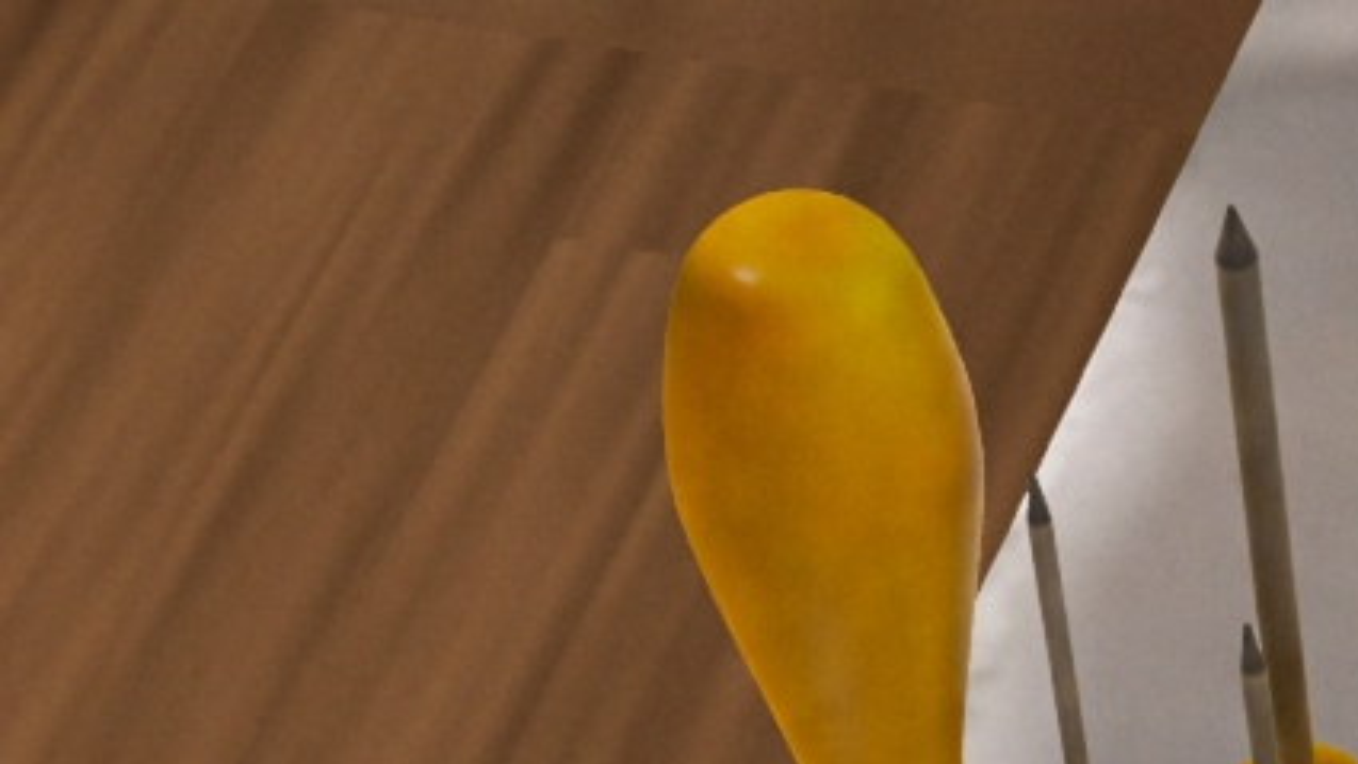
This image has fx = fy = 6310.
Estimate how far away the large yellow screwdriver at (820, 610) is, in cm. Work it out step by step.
Physical size ≈ 2.4 cm
Edge pixels: (728, 626), (977, 584)
Size in pixels = √((977 - 728)² + (626 - 584)²) = 253 px
Depth = focal length · physical size / size in pixels = 6310 · 2.4 / 253 = 59.9 cm
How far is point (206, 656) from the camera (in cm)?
175.2
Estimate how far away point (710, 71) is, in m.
1.889
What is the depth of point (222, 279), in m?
1.855
